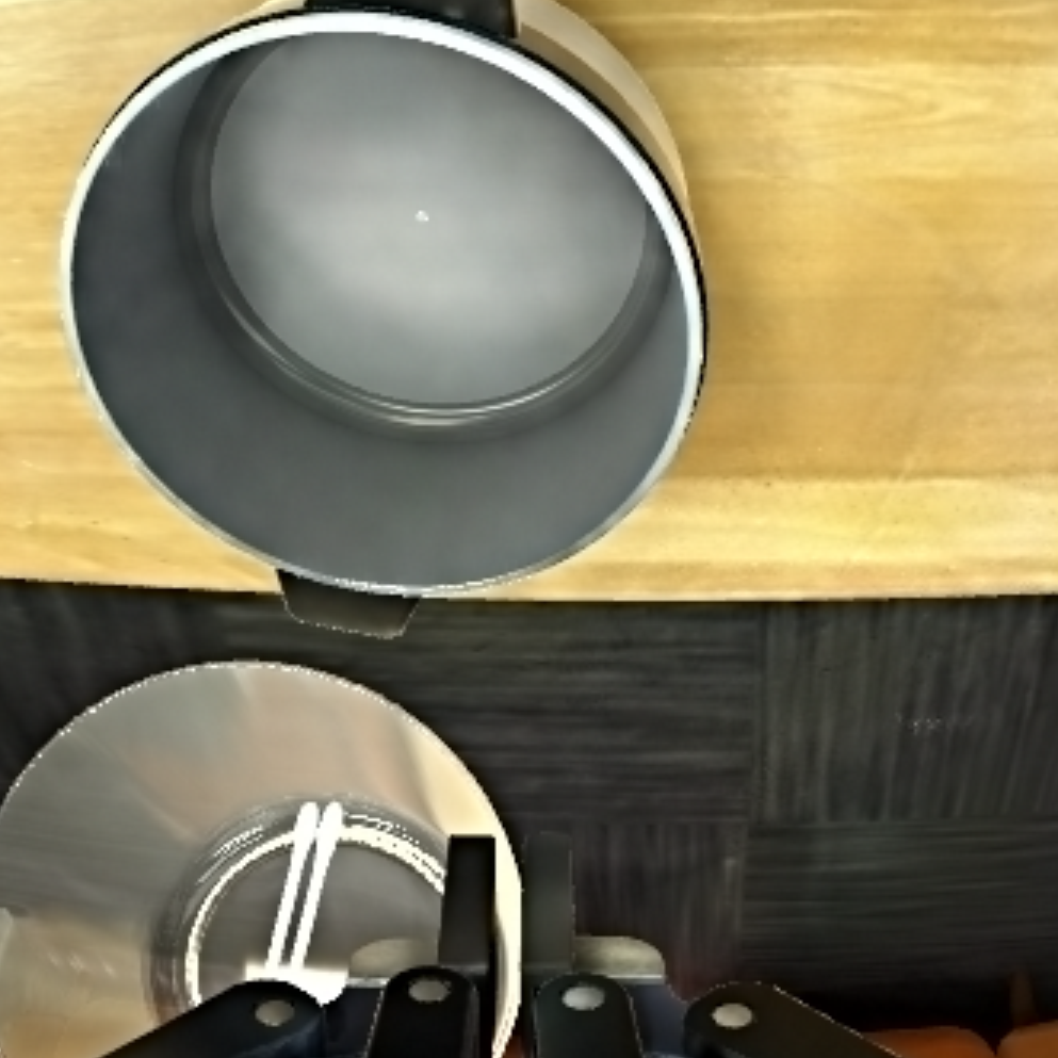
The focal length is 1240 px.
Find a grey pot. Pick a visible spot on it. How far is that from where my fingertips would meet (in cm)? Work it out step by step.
Where the fingertips would meet: at (509, 891), depth ≈ 18.4 cm
Grey pot: at (493, 266), depth ≈ 28.2 cm
Ahead = object depth − fingertip depth = 28.2 − 18.4 = 9.8 cm
Right of the fingertips ≈ -0.5 cm
Down from the fingertips ≈ -10.5 cm
Straight-line distance = √(ahead² + right² + down²) = √(9.8² + (-0.5)² + (-10.5)²) = 14.4 cm
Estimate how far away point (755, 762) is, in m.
1.41
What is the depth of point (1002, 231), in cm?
26.7
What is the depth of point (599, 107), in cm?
20.5
